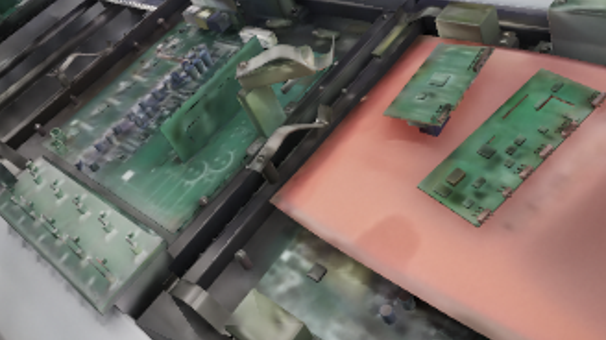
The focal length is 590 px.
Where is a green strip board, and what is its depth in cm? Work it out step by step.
Pixel: (56, 230)
Opposite edges: (39, 247), (90, 192)
Size in pixels = √((90 - 39)² + (247 - 192)²) = 75 px
True size ≈ 4.5 cm
Distance = focal length · true size / size in pixels = 590 · 4.5 / 75 = 35.4 cm
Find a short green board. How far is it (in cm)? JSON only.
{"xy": [446, 91], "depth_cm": 31.8}
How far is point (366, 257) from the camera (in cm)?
28.3
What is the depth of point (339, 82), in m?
0.408
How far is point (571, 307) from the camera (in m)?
0.239
